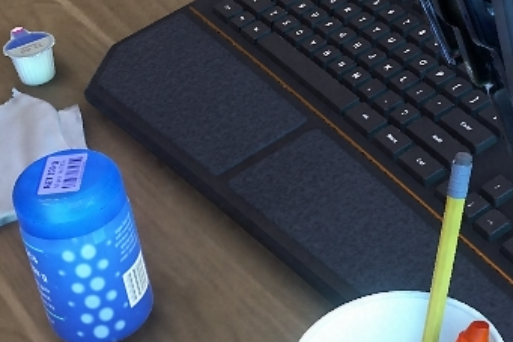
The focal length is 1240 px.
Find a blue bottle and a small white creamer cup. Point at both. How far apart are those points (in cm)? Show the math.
Blue bottle: pixel (95, 226), depth ≈ 63.2 cm
Small white creamer cup: pixel (24, 50), depth ≈ 90.2 cm
Gap across the image ≈ 15.6 cm
Depth gap = 90.2 - 63.2 = 27.0 cm
Total distance = sqrt(gap across the image^2 + depth gap^2) = sqrt(15.6^2 + 27.0^2) = 31.2 cm
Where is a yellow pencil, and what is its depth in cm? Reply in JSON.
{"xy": [459, 171], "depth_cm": 49.7}
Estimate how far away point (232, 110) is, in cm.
80.8
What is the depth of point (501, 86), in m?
0.40
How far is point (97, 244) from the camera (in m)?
0.64
